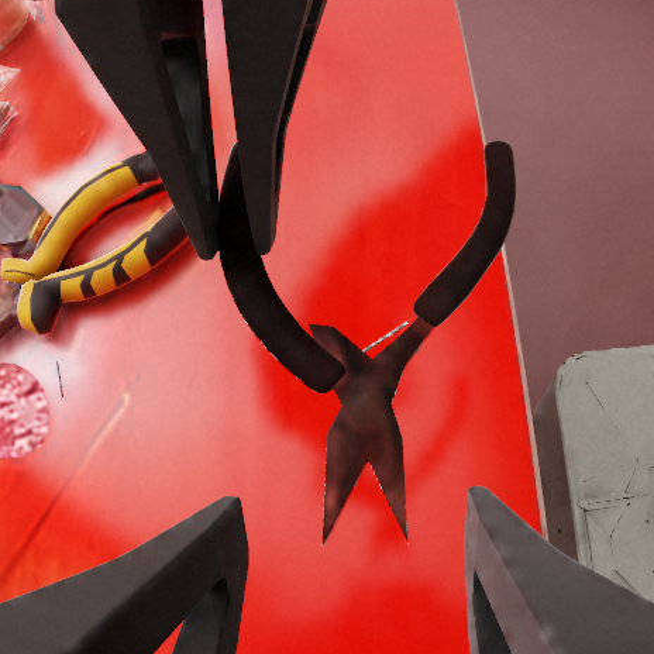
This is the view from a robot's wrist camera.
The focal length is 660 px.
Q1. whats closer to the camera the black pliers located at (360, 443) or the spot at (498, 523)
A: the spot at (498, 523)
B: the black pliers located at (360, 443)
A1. A

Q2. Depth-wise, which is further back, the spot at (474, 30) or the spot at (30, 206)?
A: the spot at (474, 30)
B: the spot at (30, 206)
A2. A

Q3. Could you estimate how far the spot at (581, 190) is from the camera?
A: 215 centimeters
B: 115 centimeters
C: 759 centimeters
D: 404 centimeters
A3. B

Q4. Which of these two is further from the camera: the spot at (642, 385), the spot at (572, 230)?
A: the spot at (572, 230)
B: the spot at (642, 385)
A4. A

